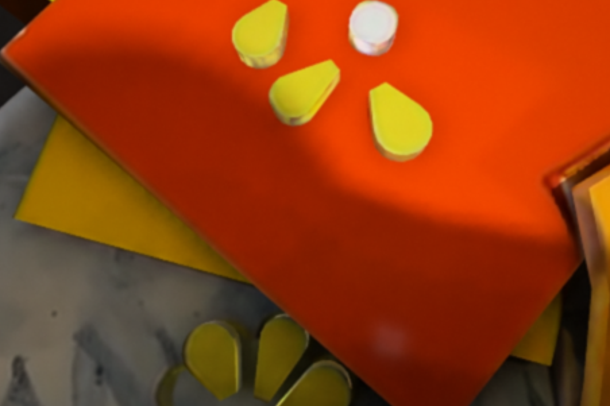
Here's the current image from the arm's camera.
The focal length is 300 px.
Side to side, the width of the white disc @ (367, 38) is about one centimetre.
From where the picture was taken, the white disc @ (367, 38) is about seven centimetres away.
